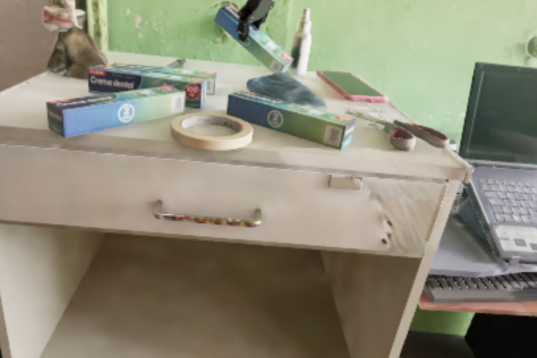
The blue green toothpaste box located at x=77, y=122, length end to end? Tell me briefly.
Estimated 184 millimetres.

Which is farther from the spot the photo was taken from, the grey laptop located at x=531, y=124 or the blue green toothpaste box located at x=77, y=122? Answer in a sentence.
The grey laptop is the farther one.

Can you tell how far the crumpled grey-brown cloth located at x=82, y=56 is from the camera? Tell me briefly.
Close to 717 millimetres.

